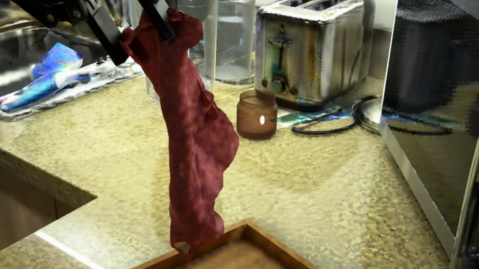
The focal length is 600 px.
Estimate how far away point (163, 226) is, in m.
0.72
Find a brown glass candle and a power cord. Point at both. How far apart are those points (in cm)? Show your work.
Brown glass candle: at (252, 116), depth ≈ 90.6 cm
Power cord: at (303, 132), depth ≈ 93.7 cm
Offset across the image ≈ 8.5 cm
Depth offset = 93.7 − 90.6 = 3.1 cm
Straight-line distance = √(offset across the image² + depth offset²) = √(8.5² + 3.1²) = 9.0 cm
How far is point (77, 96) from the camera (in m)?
1.07
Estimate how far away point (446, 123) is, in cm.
64.4
